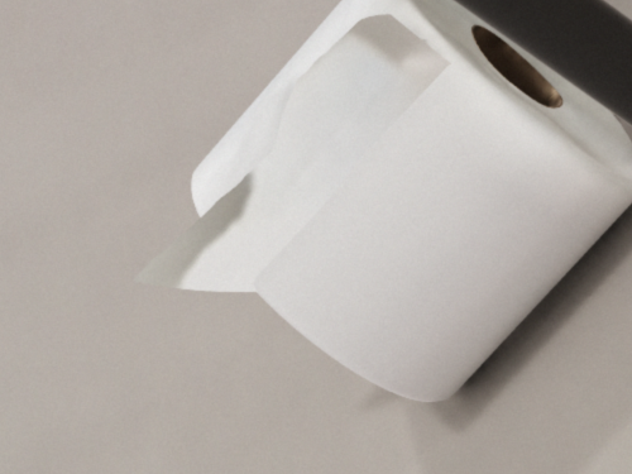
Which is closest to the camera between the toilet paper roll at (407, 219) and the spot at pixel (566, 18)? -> The spot at pixel (566, 18) is nearer the lens.
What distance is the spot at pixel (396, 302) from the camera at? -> Roughly 95.8 centimetres.
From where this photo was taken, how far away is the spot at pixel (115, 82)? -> 136.4 centimetres or so.
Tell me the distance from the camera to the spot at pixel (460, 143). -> Roughly 93.8 centimetres from the viewpoint.
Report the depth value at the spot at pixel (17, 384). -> Around 129.0 centimetres.
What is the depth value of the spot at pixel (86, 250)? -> Looks like 130.2 centimetres.
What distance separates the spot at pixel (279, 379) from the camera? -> 112.0 centimetres or so.
